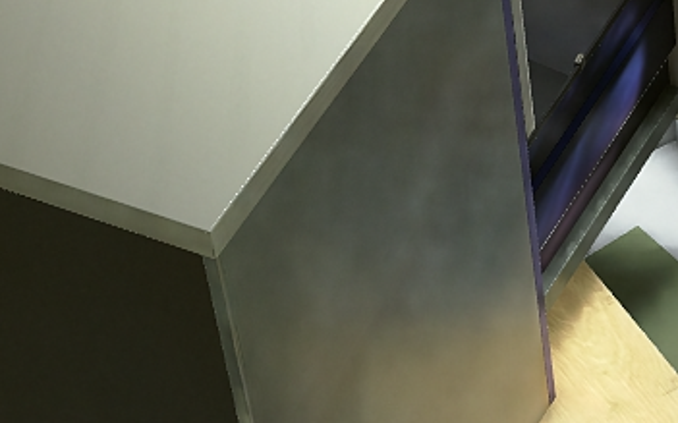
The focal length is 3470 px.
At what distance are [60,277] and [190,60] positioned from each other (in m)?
0.196

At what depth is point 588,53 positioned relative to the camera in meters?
3.207

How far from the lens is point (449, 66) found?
2.854 m

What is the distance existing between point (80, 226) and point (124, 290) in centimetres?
6.6

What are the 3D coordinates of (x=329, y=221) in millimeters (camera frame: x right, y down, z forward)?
(-8, 8, 2732)

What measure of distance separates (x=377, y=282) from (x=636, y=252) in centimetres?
80.6

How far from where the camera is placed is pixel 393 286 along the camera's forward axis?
113.35 inches

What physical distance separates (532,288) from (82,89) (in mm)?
635

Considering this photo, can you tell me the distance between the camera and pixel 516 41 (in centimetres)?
296.7

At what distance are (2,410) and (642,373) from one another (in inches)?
27.76

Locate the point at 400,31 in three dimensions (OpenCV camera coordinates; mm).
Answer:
(49, -142, 2751)

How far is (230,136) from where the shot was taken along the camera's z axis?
2621 millimetres

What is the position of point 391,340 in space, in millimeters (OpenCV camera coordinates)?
(44, 108, 2907)

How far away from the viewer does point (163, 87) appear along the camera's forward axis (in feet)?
8.748

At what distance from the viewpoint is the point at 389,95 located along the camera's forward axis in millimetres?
2766

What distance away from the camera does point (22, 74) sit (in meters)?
2.696

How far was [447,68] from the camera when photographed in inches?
112.28
